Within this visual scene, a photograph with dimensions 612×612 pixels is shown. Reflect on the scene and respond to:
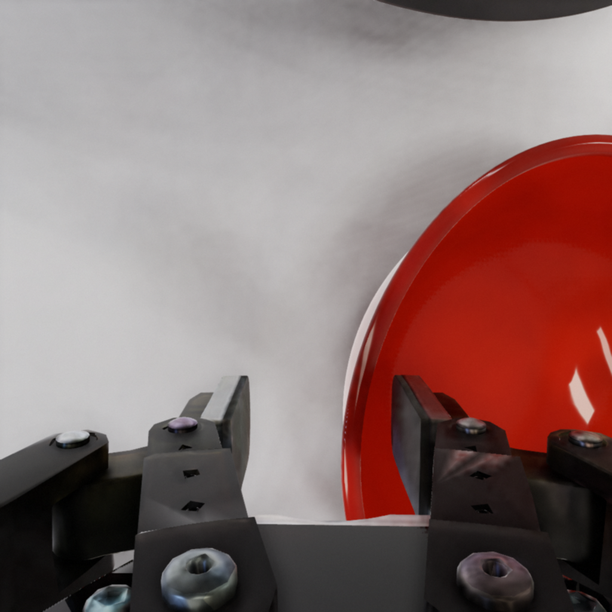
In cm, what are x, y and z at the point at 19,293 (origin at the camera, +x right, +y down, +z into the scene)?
(-7.7, -0.3, 15.7)

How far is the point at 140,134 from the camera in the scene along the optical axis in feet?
0.536

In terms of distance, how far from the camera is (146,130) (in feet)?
0.537

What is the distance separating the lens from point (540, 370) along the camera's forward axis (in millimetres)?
230

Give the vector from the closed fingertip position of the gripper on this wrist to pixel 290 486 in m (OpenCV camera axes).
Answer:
(-0.009, 0.034, 0.045)

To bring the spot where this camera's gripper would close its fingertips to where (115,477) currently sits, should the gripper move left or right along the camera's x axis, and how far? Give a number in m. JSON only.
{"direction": "left", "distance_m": 0.036}

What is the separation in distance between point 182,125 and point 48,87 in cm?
3.6

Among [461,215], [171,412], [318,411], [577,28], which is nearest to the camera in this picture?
[461,215]

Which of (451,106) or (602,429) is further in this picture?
(602,429)

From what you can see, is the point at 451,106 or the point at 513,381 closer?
the point at 451,106

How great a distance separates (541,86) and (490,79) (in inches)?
0.95

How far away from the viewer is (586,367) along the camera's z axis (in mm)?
231

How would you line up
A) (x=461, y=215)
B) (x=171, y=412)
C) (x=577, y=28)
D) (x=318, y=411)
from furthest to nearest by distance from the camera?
(x=577, y=28)
(x=318, y=411)
(x=171, y=412)
(x=461, y=215)

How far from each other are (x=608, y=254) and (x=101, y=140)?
0.574 feet

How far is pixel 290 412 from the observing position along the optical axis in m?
0.195

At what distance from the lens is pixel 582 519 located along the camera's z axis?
96mm

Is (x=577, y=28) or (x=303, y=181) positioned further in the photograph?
(x=577, y=28)

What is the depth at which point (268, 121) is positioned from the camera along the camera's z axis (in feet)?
0.582

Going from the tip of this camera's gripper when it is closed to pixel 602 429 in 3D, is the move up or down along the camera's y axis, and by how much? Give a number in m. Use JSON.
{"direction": "down", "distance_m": 0.021}

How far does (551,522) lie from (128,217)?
0.424ft

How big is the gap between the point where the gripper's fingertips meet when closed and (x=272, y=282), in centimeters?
4.9

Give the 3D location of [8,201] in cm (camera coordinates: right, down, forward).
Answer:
(-7.8, -2.7, 15.2)

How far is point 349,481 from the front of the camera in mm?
140

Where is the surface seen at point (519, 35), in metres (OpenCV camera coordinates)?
(0.077, -0.098, 0.210)

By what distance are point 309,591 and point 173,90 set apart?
14.3 centimetres

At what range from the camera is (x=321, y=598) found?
6.2 cm

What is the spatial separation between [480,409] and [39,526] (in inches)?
6.73
